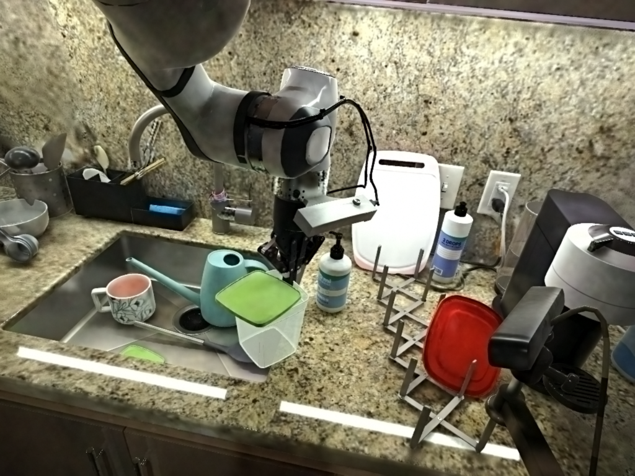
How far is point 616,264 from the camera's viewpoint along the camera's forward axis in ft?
1.75

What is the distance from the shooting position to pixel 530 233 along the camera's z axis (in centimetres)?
78.9

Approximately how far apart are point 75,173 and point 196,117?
2.674ft

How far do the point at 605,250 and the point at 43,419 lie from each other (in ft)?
3.26

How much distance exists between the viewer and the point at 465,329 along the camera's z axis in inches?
27.19

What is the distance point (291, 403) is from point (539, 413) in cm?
42.2

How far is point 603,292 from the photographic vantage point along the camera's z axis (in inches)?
21.88

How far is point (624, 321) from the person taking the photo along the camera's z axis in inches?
22.30

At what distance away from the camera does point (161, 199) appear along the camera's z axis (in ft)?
3.70

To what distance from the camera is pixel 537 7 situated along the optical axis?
1.751 feet

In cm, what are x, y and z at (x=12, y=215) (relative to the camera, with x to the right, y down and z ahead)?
(-80.5, -5.8, 102.7)

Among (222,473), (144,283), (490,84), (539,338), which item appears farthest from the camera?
(144,283)

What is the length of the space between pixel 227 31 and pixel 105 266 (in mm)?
916

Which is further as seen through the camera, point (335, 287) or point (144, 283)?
point (144, 283)

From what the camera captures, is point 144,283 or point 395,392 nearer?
point 395,392

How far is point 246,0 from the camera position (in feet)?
0.90

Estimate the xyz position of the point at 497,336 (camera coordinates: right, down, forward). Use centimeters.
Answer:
(16.5, 9.0, 35.6)

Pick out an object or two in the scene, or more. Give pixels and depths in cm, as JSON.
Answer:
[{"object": "kitchen utensil", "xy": [57, 147], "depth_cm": 100.8}, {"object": "green lid", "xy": [248, 304], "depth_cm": 60.9}, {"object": "metal dish rack", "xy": [404, 389], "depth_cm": 65.1}, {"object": "mug", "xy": [124, 306], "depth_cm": 92.6}, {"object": "black sink caddy", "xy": [110, 206], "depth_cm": 106.6}, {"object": "gray measuring cups", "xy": [20, 247], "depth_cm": 91.1}]
